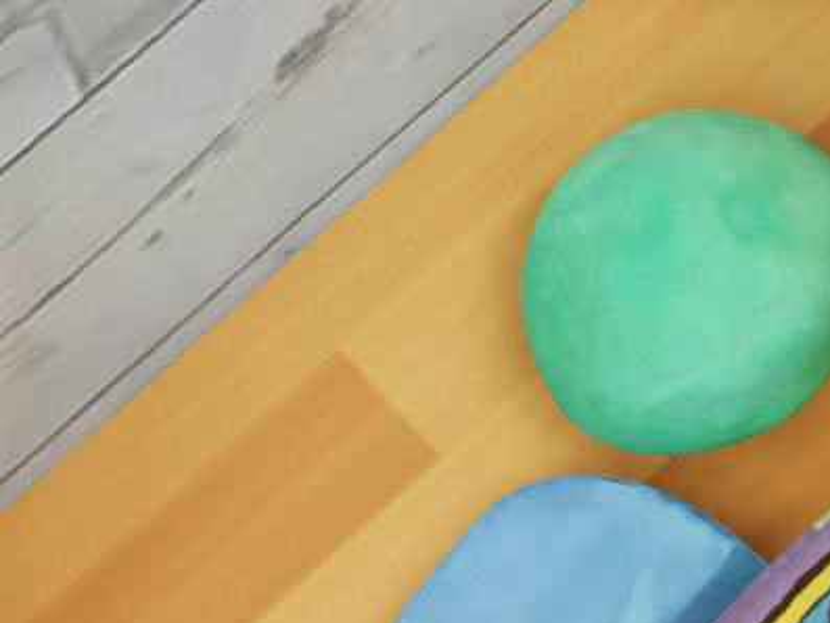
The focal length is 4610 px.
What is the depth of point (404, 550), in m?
0.89
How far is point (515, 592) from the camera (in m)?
0.88
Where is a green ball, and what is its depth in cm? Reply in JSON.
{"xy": [743, 293], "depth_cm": 84.3}
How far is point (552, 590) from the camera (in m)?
0.88
